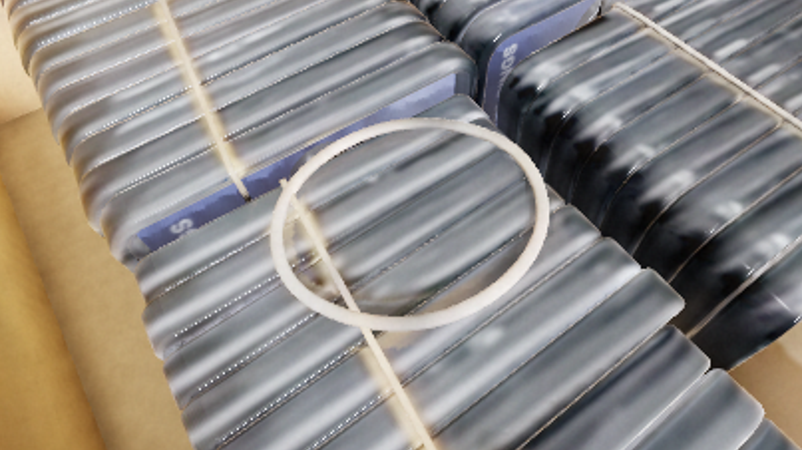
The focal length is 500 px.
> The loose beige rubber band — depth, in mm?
The photo places the loose beige rubber band at a depth of 108 mm.
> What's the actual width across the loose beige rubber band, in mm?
The real width of the loose beige rubber band is roughly 52 mm.
